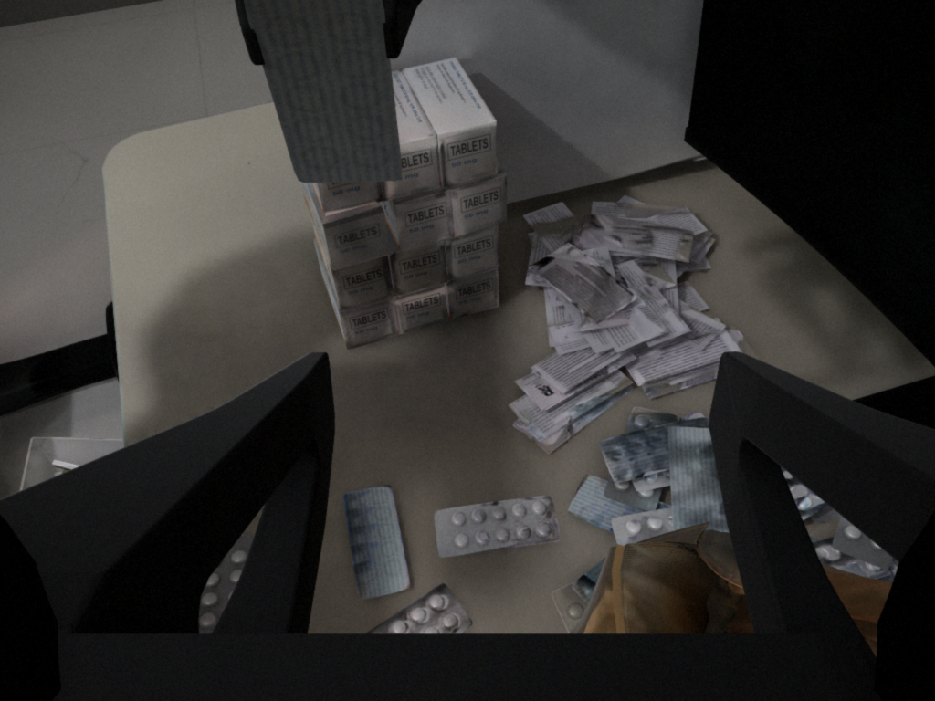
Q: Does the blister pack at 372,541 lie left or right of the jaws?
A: left
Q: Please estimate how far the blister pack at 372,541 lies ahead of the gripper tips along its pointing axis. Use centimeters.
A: around 29 cm
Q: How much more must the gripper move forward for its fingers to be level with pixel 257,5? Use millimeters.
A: around 120 mm
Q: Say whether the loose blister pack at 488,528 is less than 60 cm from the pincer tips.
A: yes
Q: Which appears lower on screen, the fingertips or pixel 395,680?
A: pixel 395,680
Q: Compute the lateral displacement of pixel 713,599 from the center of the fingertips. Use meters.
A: 0.05 m right
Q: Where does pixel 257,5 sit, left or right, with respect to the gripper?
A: left
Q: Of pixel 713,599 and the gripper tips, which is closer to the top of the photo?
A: the gripper tips
